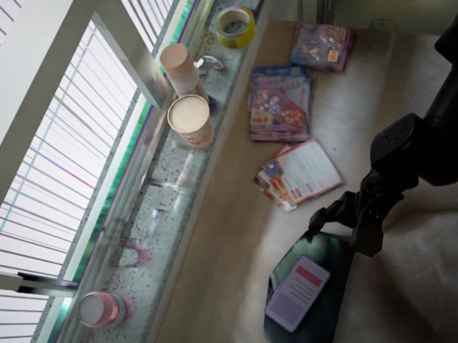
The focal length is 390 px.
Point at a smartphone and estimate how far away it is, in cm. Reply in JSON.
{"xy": [308, 283], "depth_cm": 87.7}
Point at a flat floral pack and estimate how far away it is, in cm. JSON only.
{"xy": [327, 49], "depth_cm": 113.4}
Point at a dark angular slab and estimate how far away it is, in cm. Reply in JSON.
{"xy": [338, 263], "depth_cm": 88.9}
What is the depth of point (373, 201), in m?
0.712
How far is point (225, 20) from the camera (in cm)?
102.9
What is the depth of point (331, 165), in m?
1.012
